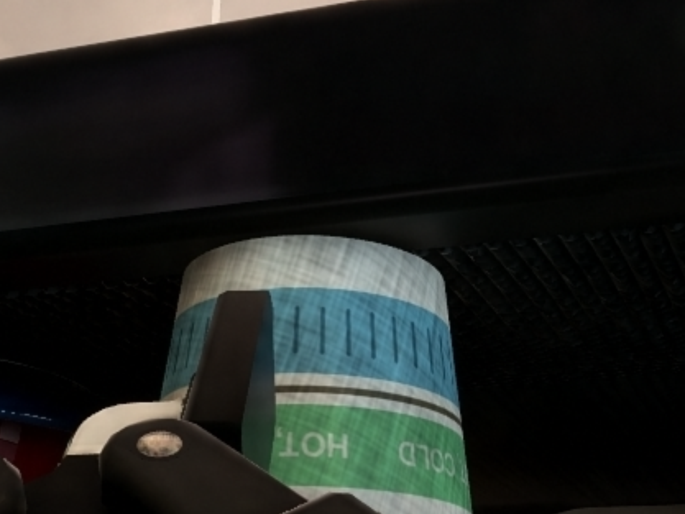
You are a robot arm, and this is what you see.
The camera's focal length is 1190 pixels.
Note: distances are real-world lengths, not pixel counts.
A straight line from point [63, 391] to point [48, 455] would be 21 mm long.
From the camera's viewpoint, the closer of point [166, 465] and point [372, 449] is point [166, 465].
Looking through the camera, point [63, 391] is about 327 mm away.
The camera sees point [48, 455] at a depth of 334 mm.
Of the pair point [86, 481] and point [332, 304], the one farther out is point [332, 304].
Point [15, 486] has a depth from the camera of 110 mm.
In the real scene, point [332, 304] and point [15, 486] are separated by 132 mm, point to point.
